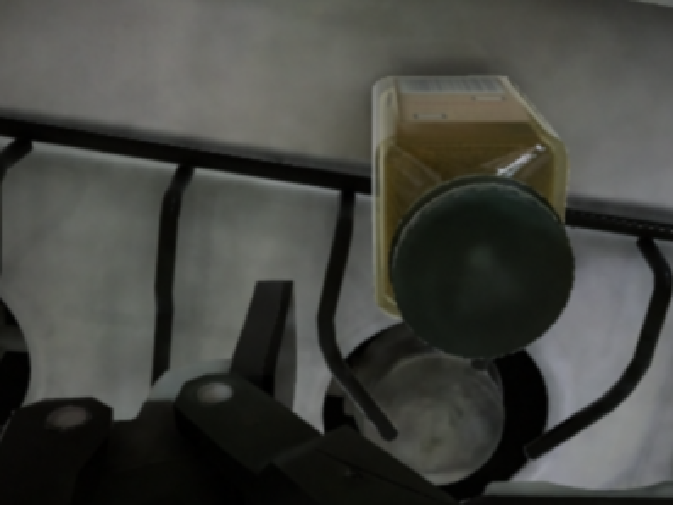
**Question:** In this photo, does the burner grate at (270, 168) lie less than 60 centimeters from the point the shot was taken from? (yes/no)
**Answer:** yes

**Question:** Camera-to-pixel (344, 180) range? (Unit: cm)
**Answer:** The depth is 29.3 centimeters.

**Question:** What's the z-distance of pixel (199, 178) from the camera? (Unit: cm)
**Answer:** Around 32.0 centimeters.

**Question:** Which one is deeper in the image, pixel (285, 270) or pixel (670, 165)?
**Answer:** Pixel (285, 270) is farther.

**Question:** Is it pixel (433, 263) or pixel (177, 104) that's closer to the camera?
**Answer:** Pixel (433, 263), I think.

